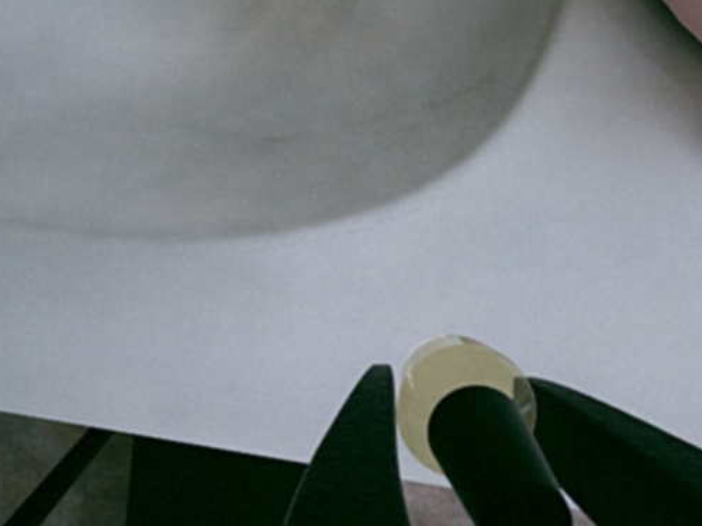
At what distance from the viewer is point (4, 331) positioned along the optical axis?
0.209 m

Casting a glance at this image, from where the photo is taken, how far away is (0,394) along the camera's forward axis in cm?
21.3

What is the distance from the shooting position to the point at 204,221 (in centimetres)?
21.4

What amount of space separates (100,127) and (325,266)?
0.541 feet

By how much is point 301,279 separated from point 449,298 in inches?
2.21

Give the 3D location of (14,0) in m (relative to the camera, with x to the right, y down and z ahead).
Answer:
(-0.191, -0.149, 0.288)

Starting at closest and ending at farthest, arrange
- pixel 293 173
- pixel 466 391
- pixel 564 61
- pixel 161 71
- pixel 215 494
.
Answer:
pixel 466 391
pixel 564 61
pixel 293 173
pixel 161 71
pixel 215 494

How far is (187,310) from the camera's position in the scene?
0.209 metres

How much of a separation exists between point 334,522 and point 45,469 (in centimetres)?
129.2

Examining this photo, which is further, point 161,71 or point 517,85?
point 161,71

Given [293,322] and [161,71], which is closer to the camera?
[293,322]

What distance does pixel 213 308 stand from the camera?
20.9 cm

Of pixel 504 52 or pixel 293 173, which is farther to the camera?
pixel 293 173

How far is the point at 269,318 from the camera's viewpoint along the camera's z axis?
21.0 cm

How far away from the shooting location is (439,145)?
21.2cm

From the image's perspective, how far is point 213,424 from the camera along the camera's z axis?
0.714ft

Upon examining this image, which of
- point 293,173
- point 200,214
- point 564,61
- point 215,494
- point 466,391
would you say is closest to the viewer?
point 466,391

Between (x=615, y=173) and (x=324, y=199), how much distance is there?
0.107 m

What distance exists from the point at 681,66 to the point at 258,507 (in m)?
0.982

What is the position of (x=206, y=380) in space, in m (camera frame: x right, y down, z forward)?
(-0.057, 0.046, 0.215)

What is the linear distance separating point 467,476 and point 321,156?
172 millimetres

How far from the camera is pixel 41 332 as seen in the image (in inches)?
8.24

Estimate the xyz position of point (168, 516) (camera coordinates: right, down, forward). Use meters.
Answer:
(-0.329, 0.451, 0.993)
